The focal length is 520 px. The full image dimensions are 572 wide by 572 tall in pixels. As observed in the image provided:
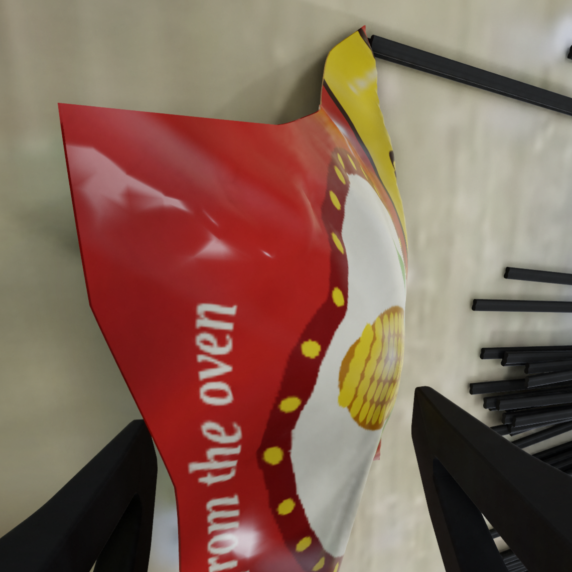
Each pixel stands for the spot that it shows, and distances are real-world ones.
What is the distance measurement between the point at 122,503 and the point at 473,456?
2.34 inches

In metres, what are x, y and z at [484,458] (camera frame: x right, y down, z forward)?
(0.029, 0.026, 0.077)

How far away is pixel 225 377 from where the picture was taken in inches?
2.43

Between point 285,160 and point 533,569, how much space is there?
0.061 m

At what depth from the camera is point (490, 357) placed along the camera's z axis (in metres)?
0.202

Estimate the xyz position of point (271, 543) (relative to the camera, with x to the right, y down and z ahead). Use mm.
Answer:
(-2, 35, 70)

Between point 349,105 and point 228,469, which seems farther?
point 349,105

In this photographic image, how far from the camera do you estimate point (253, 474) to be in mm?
67

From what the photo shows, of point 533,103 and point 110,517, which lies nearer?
point 110,517

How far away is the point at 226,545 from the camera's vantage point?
0.067 meters

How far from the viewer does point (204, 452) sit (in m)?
0.062

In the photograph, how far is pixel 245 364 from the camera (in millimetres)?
63

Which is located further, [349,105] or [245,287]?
[349,105]

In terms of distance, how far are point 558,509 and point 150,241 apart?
0.058 m

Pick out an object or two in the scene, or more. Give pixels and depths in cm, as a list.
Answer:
- red snack bag [296, 329]: 6.5 cm

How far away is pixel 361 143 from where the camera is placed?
0.133m

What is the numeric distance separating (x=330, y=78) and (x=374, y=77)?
0.061 ft

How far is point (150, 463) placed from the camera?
0.110m
